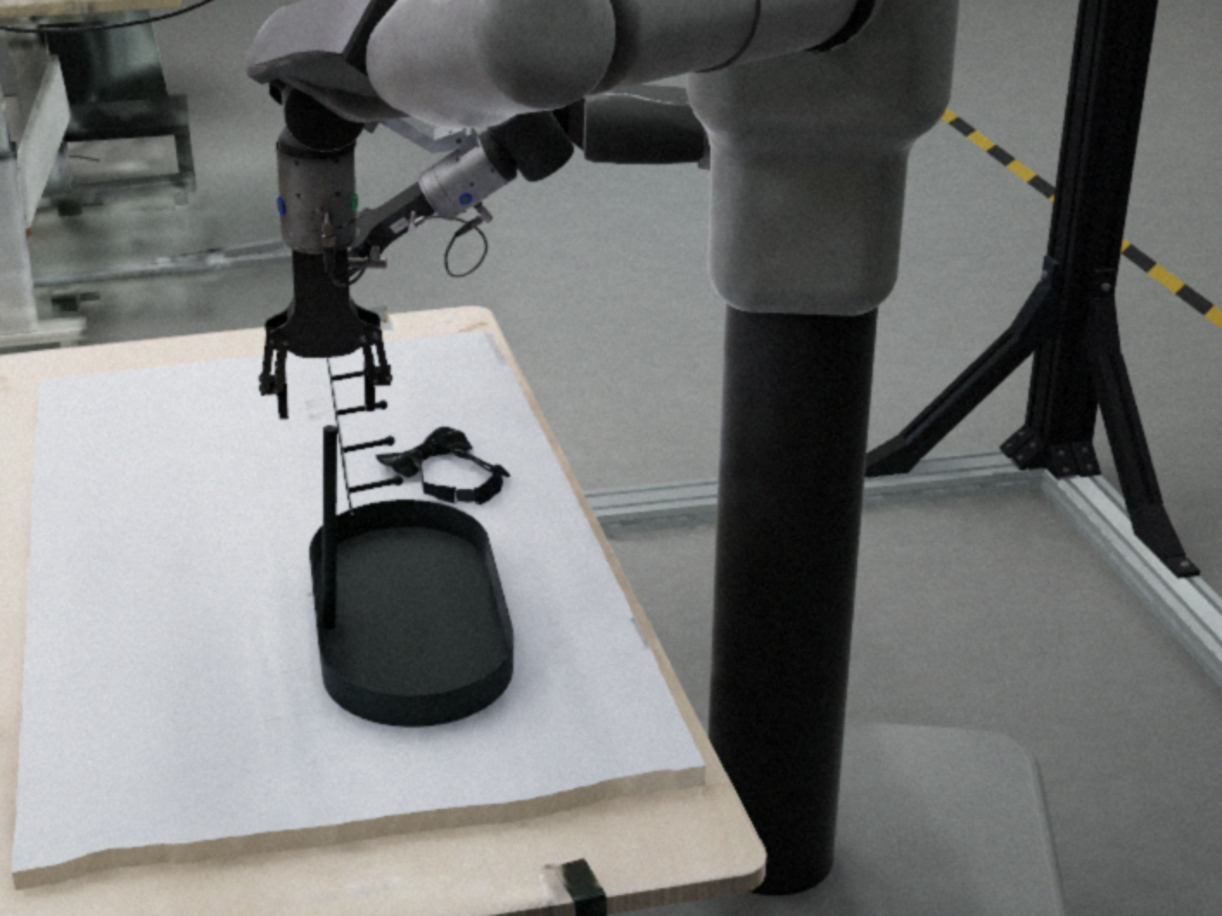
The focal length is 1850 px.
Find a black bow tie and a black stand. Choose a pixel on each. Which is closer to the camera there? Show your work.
Black bow tie: at (434, 446), depth: about 181.2 cm
Black stand: at (436, 581), depth: about 161.2 cm
Comparison: 161.2 < 181.2
Closer to the camera: black stand
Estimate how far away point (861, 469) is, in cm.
162.8
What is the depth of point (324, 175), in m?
1.34
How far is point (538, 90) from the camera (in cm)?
100.9
